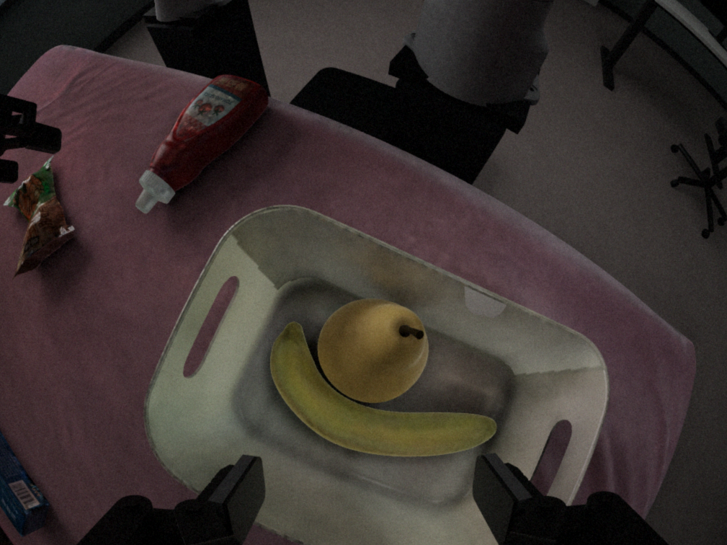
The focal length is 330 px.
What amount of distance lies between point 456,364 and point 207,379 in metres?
0.190

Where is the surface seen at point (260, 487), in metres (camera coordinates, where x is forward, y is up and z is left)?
(0.104, -0.084, 0.040)

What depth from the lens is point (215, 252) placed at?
0.158 m

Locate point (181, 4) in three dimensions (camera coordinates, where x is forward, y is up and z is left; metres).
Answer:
(0.345, 0.433, 0.294)

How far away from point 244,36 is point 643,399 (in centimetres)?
84.3

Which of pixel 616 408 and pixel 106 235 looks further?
pixel 106 235

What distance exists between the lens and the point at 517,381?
0.241 metres

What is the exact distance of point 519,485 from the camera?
8.2cm

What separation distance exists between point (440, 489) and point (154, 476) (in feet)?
0.832

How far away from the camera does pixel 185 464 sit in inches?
5.50

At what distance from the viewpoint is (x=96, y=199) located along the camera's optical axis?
285 mm

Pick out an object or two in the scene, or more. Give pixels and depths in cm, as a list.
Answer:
- yellow pear (367, 357): 17.1 cm
- red ketchup bottle (229, 98): 27.7 cm
- yellow banana (354, 427): 20.5 cm

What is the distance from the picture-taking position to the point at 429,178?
0.303 m

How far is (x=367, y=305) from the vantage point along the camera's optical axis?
195 millimetres

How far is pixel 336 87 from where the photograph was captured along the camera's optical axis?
40.77 inches

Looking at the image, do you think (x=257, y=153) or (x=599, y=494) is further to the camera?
(x=257, y=153)

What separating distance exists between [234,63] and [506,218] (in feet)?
1.893

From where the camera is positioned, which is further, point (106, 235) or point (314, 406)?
point (106, 235)
